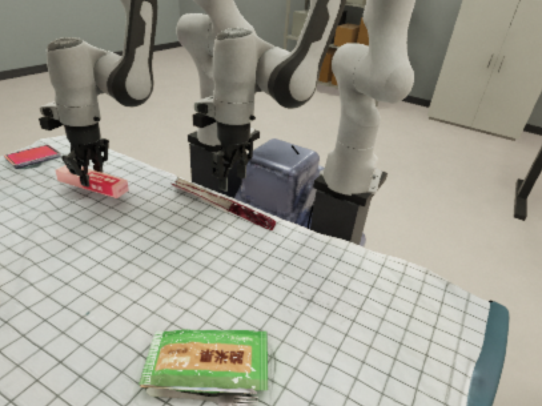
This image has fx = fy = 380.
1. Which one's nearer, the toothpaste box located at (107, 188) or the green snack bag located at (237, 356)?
The green snack bag.
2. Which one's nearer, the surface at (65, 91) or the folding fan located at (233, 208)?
The surface at (65, 91).
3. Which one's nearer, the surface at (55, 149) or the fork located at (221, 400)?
The fork located at (221, 400).
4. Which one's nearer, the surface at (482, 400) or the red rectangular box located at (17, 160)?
The surface at (482, 400).
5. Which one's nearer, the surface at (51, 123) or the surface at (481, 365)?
The surface at (481, 365).
